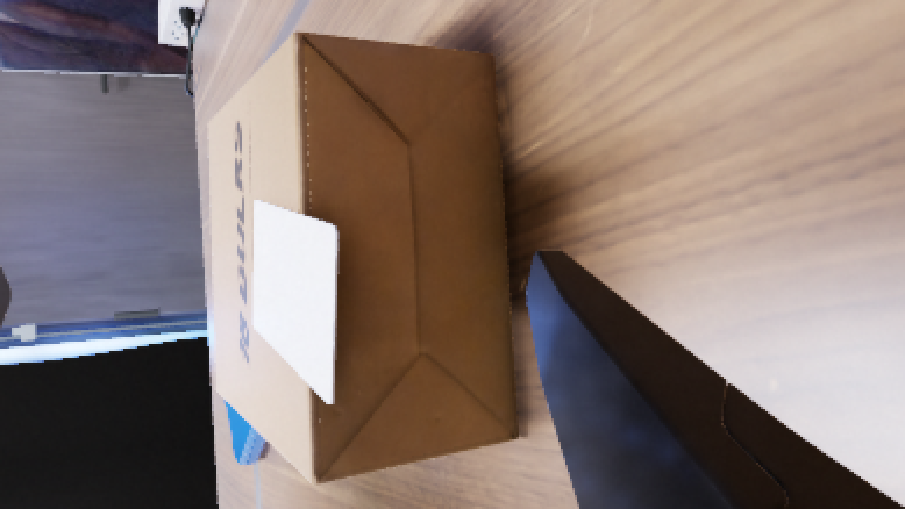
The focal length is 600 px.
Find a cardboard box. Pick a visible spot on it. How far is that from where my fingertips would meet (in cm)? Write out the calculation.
Where the fingertips would meet: pixel (267, 274), depth ≈ 10.0 cm
Cardboard box: pixel (403, 115), depth ≈ 22.0 cm
Ahead = object depth − fingertip depth = 22.0 − 10.0 = 12.0 cm
Right of the fingertips ≈ 3.0 cm
Down from the fingertips ≈ -4.8 cm
Straight-line distance = √(ahead² + right² + down²) = √(12.0² + 3.0² + (-4.8)²) = 13.3 cm
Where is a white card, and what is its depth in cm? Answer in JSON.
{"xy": [305, 289], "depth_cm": 19.3}
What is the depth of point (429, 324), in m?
0.219
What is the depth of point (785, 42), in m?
0.144
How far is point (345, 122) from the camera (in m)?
0.209
